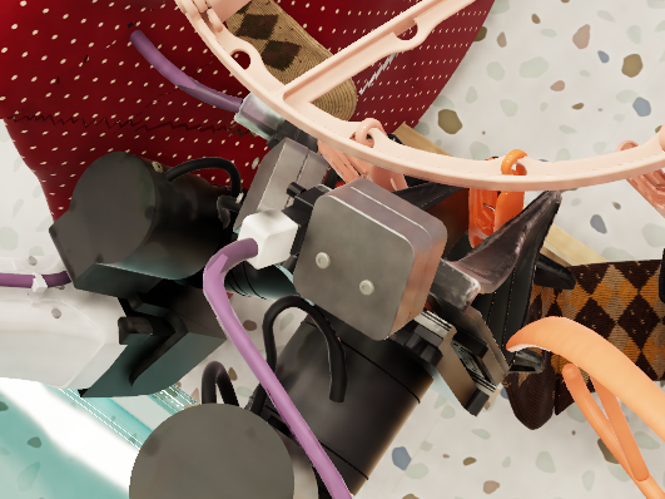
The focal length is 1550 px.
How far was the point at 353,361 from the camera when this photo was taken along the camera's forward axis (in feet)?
1.945

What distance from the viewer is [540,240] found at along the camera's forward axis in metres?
0.670

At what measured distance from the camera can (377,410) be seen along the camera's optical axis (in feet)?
1.953

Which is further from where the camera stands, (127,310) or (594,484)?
(594,484)

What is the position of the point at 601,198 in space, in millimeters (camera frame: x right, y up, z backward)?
(177, 33, -1019)

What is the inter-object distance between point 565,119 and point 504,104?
0.142ft

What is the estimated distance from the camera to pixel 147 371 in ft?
2.746

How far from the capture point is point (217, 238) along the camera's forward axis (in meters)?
0.791

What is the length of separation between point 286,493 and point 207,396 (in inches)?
1.87

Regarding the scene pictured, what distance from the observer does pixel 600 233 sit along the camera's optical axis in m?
1.009

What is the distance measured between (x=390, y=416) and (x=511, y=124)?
0.486 m

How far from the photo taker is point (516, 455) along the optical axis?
3.143 ft

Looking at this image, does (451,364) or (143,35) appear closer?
(451,364)

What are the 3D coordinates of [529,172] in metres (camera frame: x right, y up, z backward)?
(0.079, 0.031, -0.620)

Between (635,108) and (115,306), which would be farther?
(635,108)

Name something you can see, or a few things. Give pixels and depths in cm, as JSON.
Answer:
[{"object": "orange hanger", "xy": [603, 366], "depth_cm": 50.1}]

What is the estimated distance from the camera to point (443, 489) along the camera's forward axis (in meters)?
0.956

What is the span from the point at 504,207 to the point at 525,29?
1.524ft
